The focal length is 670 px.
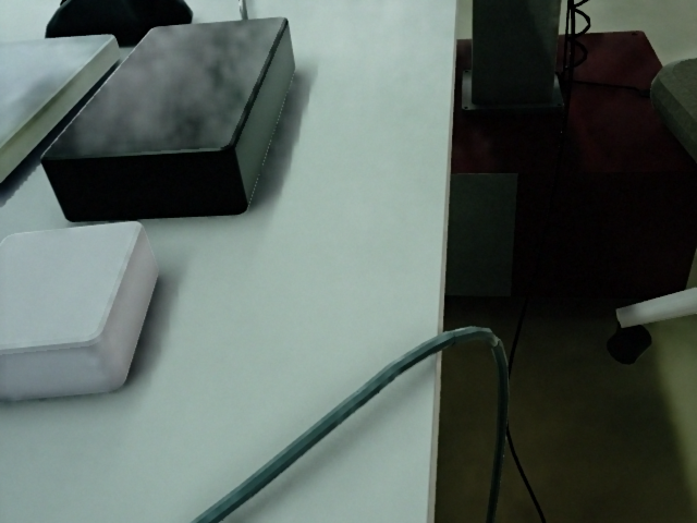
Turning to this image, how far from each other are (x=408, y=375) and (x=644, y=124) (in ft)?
3.519

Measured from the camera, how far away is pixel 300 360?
7.88 inches

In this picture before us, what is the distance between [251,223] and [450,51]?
182 mm

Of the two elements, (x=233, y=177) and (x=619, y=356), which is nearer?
(x=233, y=177)

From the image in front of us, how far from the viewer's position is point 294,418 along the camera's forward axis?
18.3 centimetres

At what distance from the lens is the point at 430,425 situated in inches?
6.95

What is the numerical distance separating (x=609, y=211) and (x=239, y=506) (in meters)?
1.010

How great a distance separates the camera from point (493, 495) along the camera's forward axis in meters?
0.325

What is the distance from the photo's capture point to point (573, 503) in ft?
3.069

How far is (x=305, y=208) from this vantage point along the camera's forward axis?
0.870 feet

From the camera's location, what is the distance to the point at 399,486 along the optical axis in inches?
6.43

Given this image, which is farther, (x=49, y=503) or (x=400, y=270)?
(x=400, y=270)

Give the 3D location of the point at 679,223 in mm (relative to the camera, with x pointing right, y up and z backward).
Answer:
(517, 59, -1054)

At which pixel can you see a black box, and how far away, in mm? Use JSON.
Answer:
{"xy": [183, 157], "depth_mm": 250}

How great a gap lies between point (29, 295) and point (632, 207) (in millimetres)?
1006

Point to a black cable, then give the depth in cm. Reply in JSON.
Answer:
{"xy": [564, 119], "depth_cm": 70.8}

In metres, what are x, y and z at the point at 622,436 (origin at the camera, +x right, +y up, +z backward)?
(0.412, -0.263, -1.013)

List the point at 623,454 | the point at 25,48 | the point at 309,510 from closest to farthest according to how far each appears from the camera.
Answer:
1. the point at 309,510
2. the point at 25,48
3. the point at 623,454

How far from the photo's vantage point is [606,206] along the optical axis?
105.3cm
